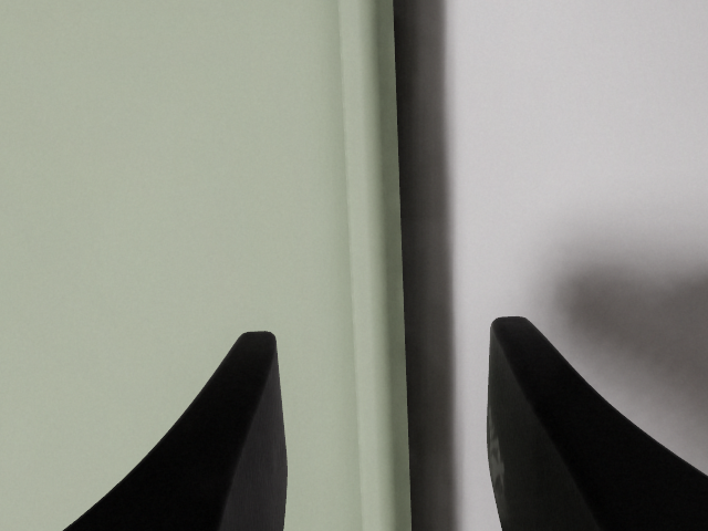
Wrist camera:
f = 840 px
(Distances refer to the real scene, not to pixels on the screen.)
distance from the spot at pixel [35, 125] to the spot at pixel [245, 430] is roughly 146 millimetres
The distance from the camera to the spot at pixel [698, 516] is 67 millimetres.
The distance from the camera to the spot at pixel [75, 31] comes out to 191 millimetres.
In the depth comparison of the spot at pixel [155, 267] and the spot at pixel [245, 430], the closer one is the spot at pixel [245, 430].
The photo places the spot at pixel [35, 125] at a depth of 204 millimetres.
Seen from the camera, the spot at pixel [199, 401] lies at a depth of 91 millimetres.
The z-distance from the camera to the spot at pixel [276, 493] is 103 millimetres.
